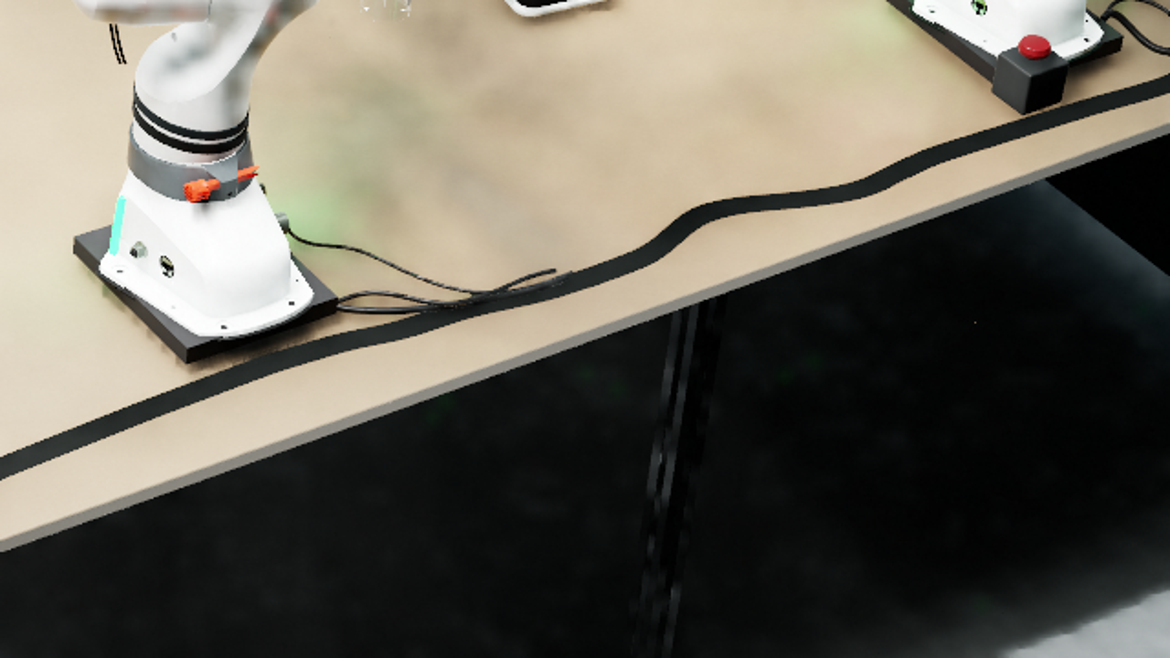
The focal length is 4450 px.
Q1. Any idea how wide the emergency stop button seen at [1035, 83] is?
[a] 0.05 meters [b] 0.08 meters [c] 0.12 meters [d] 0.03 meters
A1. b

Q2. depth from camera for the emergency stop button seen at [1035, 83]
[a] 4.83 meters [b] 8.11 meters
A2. a

